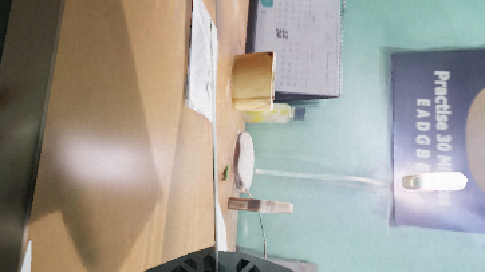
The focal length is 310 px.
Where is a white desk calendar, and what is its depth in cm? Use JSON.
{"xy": [272, 19], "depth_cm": 63.6}
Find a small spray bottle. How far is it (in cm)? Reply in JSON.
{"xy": [257, 205], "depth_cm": 52.6}
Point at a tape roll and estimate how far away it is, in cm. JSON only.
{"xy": [247, 91], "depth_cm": 50.5}
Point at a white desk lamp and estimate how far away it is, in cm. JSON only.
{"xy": [441, 180], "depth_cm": 55.9}
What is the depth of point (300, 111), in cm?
63.4
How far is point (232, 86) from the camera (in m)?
0.51
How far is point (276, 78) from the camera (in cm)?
61.7
